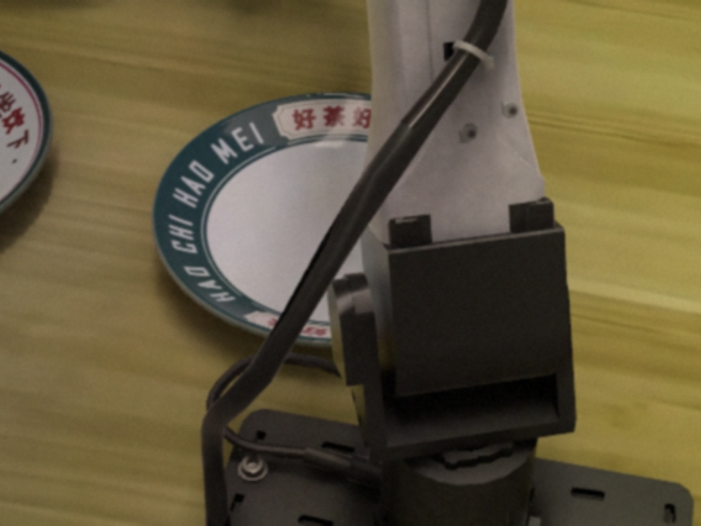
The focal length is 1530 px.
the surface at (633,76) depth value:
88.9 centimetres.
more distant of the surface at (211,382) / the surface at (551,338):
The surface at (211,382).
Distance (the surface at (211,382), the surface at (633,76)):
32.9 centimetres.
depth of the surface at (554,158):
83.7 centimetres.
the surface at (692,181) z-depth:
82.4 centimetres.
